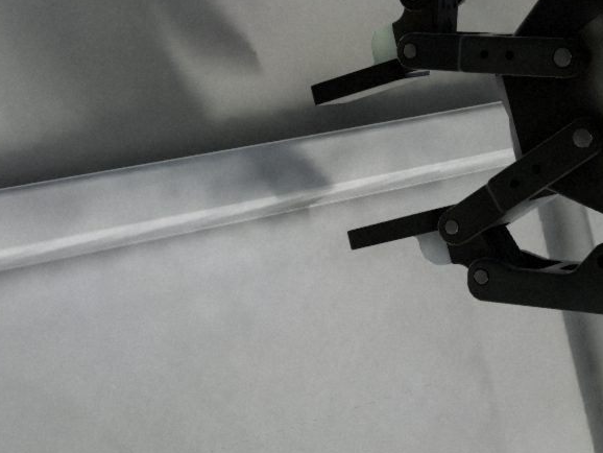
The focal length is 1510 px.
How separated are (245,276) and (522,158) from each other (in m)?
0.110

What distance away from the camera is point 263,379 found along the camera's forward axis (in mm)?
527

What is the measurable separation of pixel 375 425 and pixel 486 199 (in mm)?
106

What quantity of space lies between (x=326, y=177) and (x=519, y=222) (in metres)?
0.105

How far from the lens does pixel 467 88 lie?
0.606 metres

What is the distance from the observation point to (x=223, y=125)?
1.764ft

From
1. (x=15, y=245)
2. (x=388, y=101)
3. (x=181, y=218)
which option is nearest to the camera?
(x=15, y=245)

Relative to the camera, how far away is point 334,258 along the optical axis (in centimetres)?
55.2

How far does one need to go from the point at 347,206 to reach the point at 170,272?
0.081m

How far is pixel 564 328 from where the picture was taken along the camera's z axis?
0.613 m

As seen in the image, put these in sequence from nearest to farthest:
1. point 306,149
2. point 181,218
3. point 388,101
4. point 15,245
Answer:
1. point 15,245
2. point 181,218
3. point 306,149
4. point 388,101

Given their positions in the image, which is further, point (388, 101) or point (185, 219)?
point (388, 101)

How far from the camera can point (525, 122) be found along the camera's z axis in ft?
1.586

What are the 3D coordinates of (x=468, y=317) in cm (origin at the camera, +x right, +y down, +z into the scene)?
(6.5, 3.5, 58.5)

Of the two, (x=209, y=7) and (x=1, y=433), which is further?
(x=209, y=7)

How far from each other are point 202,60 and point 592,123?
146mm

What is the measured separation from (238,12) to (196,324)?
0.117 meters

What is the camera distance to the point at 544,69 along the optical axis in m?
0.471

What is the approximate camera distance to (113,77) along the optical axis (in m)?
0.515

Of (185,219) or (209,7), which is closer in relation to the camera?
(185,219)

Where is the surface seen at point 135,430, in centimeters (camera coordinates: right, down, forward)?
(-5.5, 6.7, 49.6)

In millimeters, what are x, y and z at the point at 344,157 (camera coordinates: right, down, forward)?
(16, -25, 545)

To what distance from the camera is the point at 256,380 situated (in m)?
0.526
